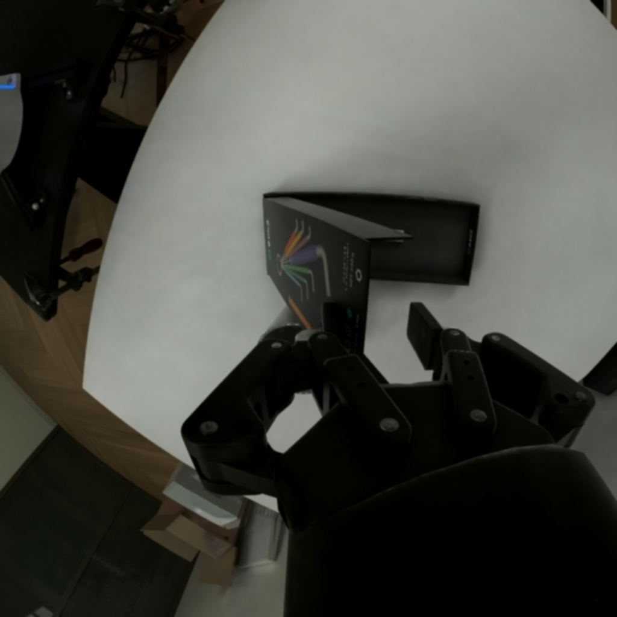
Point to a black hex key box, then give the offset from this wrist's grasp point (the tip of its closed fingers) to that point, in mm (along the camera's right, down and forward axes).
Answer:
[345,246], offset (-18, -33, -33)

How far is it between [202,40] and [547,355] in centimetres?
67.3

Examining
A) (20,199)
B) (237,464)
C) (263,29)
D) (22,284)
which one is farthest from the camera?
(22,284)

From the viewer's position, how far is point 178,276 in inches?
16.74

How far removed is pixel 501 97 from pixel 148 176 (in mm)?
472

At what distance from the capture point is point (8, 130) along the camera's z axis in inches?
9.43

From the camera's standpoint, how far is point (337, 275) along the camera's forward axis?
151 millimetres

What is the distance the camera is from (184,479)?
1178mm

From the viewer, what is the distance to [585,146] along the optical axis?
0.807 ft

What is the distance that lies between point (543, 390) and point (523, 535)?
8.1 cm

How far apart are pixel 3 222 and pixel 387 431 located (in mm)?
743

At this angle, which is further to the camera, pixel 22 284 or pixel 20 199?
pixel 22 284

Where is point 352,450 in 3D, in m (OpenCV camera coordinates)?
(0.011, 0.036, 0.072)

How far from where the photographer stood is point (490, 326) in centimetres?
37.8

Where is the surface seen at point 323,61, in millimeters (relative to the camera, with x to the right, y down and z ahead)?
(18, -284, 275)

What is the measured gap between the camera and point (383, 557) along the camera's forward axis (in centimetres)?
3.0

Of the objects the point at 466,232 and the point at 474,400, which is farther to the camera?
the point at 466,232

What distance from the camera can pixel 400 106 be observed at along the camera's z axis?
0.286 metres
